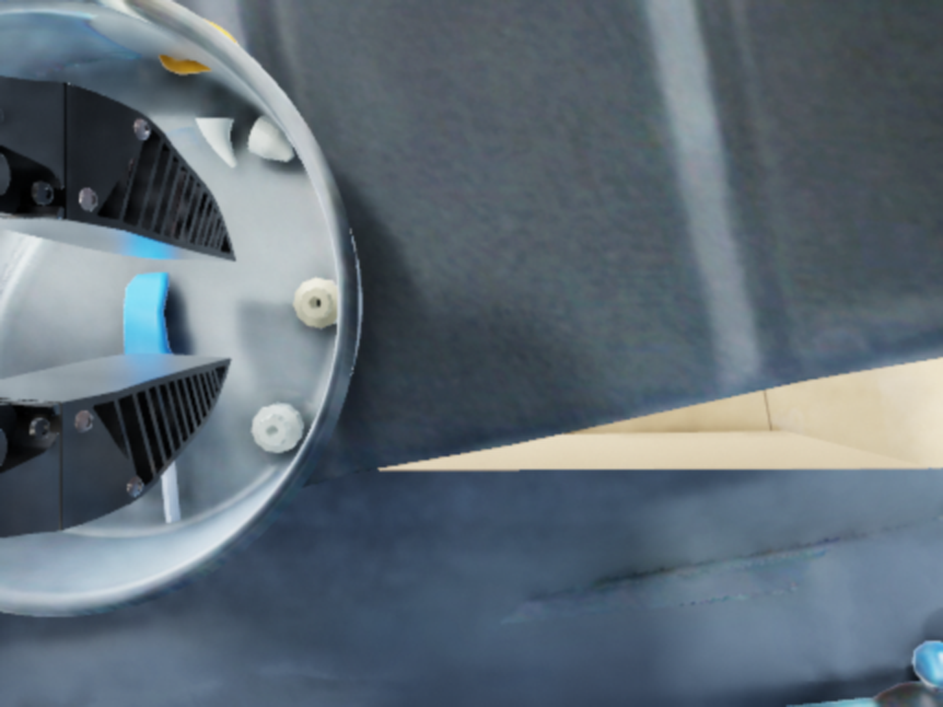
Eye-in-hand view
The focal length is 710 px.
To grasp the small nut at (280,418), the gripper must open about 1.5cm.
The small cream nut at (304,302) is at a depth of 20.3cm.
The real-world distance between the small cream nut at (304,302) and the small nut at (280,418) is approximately 3.5cm.
